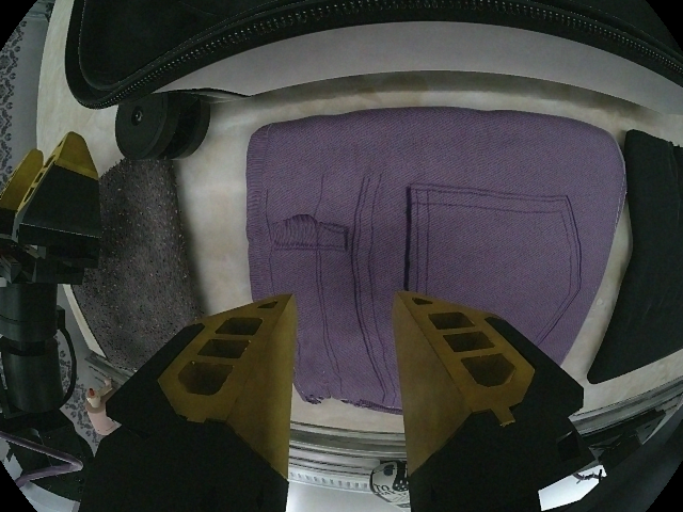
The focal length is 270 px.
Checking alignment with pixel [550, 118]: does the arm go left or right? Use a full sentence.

The side of the gripper that pixel [550, 118] is on is the right.

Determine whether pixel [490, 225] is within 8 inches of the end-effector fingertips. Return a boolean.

true

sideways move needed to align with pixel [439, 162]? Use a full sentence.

The sideways correction needed to align the end effector with pixel [439, 162] is 2.0 inches to the right.

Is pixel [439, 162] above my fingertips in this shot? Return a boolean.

True.

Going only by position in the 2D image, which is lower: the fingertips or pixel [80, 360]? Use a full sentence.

In the 2D image, pixel [80, 360] appears lower than the fingertips.

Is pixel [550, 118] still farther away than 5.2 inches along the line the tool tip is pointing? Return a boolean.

false

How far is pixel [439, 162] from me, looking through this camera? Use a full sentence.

In camera coordinates, pixel [439, 162] has a depth of 5.3 inches.

